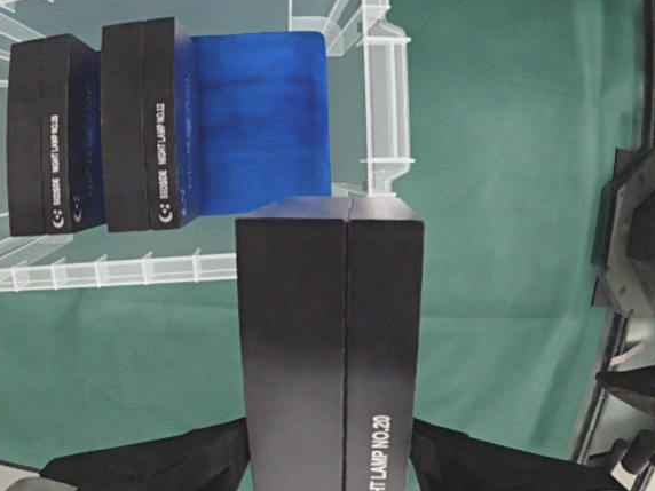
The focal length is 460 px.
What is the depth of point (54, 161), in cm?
26.3
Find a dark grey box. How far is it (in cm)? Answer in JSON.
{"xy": [118, 128], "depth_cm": 26.4}
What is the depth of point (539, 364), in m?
0.482
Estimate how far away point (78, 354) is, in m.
0.407
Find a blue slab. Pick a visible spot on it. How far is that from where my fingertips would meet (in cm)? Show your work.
Where the fingertips would meet: at (329, 423), depth ≈ 14.7 cm
Blue slab: at (255, 149), depth ≈ 36.5 cm
Forward = object depth - fingertip depth = 36.5 - 14.7 = 21.8 cm
Right of the fingertips ≈ -6.5 cm
Down from the fingertips ≈ -14.4 cm
Total distance = sqrt(forward^2 + right^2 + down^2) = sqrt(21.8^2 + (-6.5)^2 + (-14.4)^2) = 26.9 cm
